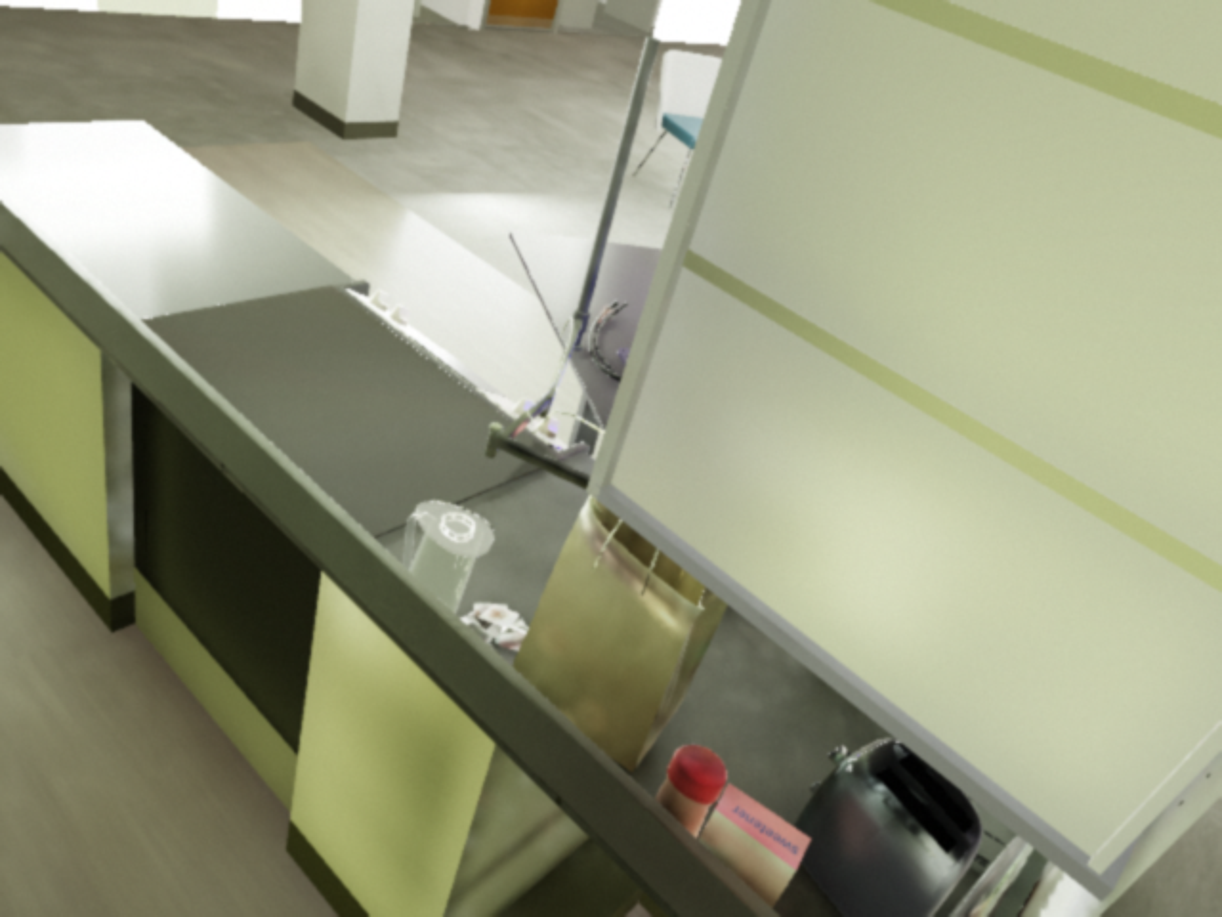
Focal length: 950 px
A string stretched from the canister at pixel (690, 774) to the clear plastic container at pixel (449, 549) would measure 47.6 cm.
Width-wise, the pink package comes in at 11.6 cm.
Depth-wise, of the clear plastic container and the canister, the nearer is the canister.
